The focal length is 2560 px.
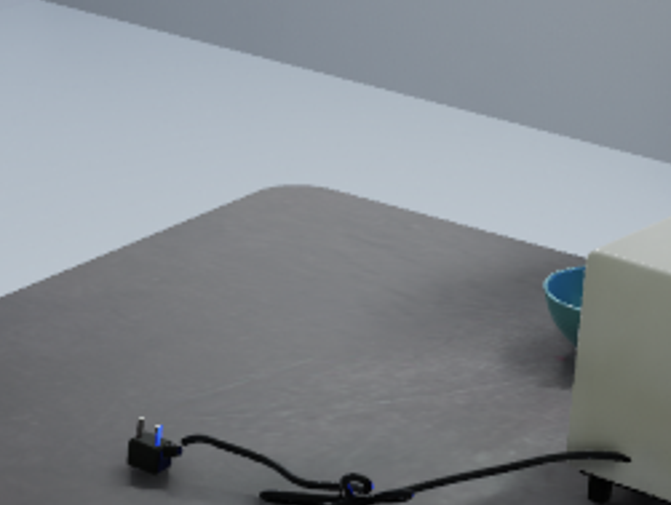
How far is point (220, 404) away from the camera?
210.5 centimetres

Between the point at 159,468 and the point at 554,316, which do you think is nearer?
the point at 159,468

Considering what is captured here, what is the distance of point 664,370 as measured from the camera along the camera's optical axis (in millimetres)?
1866

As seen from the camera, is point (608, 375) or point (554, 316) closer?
point (608, 375)

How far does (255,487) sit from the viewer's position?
1.96 metres

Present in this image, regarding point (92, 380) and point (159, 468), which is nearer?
point (159, 468)

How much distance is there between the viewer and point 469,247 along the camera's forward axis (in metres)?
2.48

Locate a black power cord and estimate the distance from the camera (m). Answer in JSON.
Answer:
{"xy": [151, 455], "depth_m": 1.961}

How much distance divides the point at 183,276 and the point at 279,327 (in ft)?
0.48

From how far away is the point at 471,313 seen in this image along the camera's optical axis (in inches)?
91.27

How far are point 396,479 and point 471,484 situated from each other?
0.06 meters

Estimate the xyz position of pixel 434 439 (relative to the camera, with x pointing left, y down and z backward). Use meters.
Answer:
(-0.079, 0.151, -2.058)

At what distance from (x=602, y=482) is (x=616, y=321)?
0.14 meters

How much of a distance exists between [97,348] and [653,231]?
52.9 cm

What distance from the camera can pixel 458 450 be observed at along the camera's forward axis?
80.35 inches

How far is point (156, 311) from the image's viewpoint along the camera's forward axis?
2.29 m

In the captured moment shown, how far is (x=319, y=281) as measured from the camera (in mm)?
2376

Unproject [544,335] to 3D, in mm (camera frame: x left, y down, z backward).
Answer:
(-186, 74, -2278)
